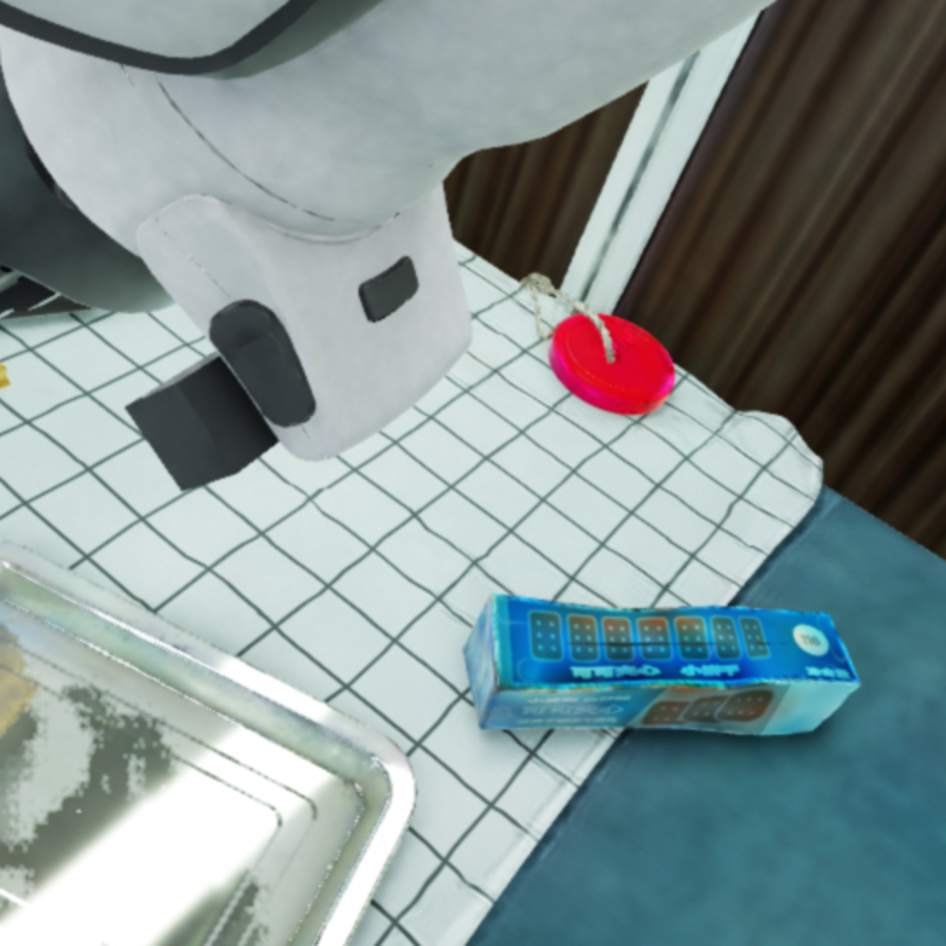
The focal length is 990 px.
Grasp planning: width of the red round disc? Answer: Somewhere near 11.0 centimetres.
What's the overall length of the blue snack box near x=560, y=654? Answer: It's 20.6 centimetres long.
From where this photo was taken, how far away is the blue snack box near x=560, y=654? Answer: Maybe 48.0 centimetres.
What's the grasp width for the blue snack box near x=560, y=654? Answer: It's about 6.5 centimetres across.
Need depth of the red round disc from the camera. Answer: Roughly 69.5 centimetres from the viewpoint.
